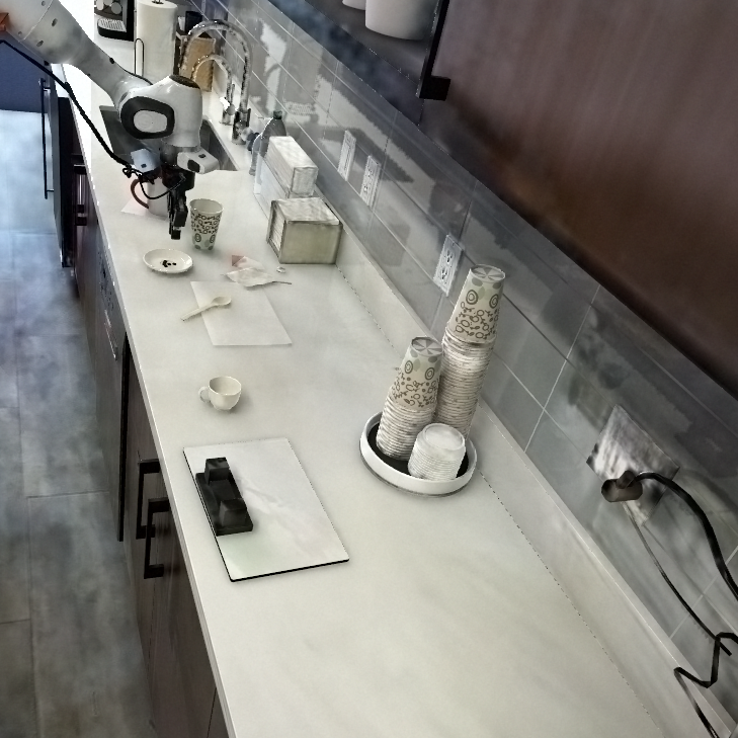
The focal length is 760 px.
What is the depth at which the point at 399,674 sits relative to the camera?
40.93 inches

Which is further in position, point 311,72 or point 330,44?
point 311,72

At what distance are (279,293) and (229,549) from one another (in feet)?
2.855

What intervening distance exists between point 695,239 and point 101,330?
5.814 ft

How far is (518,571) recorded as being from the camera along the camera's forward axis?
1.264 metres

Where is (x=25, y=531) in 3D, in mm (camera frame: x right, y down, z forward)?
(-1011, 479, 2158)

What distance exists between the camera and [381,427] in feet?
4.635

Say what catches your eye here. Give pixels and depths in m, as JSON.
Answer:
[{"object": "patterned paper cup", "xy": [212, 210], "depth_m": 1.993}, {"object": "round white tray", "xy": [390, 468], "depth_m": 1.355}, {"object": "white board", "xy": [269, 551], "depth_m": 1.168}]

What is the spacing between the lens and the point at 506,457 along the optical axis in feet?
4.548

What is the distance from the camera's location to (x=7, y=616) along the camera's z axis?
1.914 meters

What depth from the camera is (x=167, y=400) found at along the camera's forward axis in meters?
1.436

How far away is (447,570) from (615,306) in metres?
0.485

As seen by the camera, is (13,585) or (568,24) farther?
(13,585)

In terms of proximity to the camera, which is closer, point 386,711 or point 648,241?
point 648,241

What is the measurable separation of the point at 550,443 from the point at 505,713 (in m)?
0.457

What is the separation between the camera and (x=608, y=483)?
109.7 centimetres

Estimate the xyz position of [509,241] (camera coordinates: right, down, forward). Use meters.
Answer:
(0.249, -0.225, 1.398)

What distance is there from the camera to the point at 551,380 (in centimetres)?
129.8
